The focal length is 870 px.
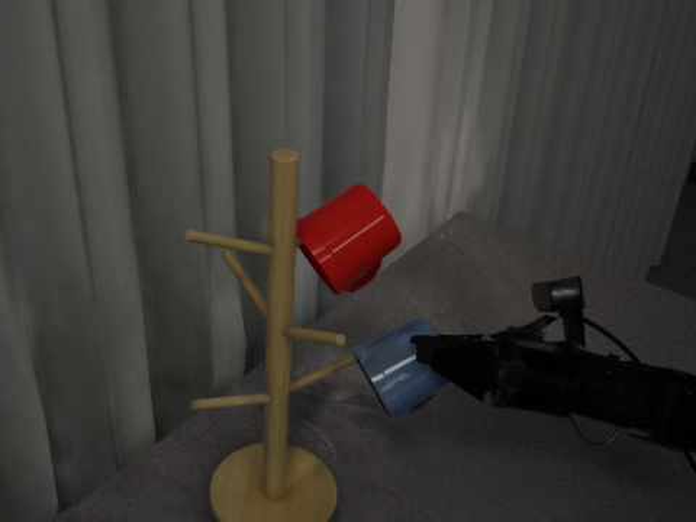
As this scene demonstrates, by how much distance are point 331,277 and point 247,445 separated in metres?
0.311

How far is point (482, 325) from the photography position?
113.5cm

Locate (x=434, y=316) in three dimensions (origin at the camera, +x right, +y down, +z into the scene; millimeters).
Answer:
(113, 74, 1146)

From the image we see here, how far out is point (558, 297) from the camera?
724mm

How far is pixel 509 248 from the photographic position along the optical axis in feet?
4.243

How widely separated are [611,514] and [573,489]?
0.044 metres

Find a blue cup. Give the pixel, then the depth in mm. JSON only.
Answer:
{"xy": [396, 382], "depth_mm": 734}

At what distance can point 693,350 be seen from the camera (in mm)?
1110

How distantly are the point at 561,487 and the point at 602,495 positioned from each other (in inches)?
1.61

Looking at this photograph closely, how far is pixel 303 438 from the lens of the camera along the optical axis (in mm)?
951

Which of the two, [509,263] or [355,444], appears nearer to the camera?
[355,444]

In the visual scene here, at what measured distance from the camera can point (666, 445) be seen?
2.407 ft

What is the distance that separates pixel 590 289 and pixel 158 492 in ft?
2.154

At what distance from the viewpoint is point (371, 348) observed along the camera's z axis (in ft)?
2.464

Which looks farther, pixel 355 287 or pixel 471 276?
pixel 471 276

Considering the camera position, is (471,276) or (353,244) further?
(471,276)

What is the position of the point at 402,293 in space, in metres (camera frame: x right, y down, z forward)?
(0.074, 0.045, 1.187)

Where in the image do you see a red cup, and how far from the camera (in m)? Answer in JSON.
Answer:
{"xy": [363, 222], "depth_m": 0.712}

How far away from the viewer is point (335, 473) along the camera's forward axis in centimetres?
91.1

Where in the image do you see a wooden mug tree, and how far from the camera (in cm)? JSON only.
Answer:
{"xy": [271, 483], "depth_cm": 84.6}
